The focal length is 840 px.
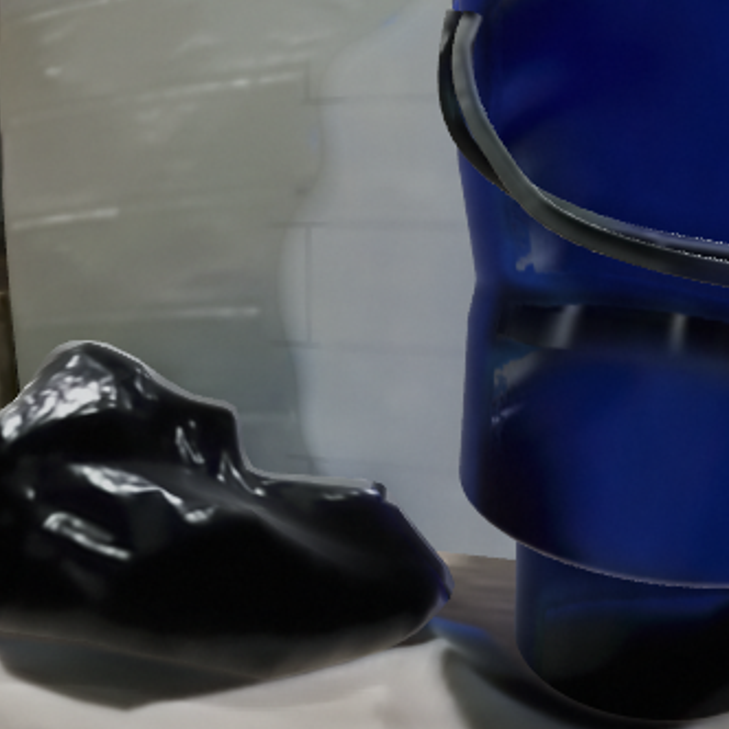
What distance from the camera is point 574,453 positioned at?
1.025 ft

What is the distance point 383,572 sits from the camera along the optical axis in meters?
0.403

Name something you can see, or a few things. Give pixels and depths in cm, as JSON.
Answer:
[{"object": "black plastic bag", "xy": [108, 532], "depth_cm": 37.2}]

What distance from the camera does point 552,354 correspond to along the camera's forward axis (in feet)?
1.034

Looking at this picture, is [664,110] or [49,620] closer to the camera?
[664,110]

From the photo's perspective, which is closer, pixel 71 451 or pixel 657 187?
pixel 657 187

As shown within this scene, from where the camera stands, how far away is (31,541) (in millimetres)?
374

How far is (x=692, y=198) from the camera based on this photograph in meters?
0.270

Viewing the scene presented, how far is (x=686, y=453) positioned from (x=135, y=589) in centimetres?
25.4

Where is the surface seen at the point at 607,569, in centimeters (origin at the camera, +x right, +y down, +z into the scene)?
(9.6, 7.9, 31.1)

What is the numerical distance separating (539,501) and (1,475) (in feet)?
0.846

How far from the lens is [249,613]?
366 mm

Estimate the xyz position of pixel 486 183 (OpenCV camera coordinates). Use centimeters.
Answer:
(5.0, -7.4, 33.4)

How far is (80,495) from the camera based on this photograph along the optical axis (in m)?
0.377

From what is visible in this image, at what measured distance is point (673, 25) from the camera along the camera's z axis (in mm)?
259

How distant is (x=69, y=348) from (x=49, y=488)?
104 mm

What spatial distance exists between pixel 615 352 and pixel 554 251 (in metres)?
0.044
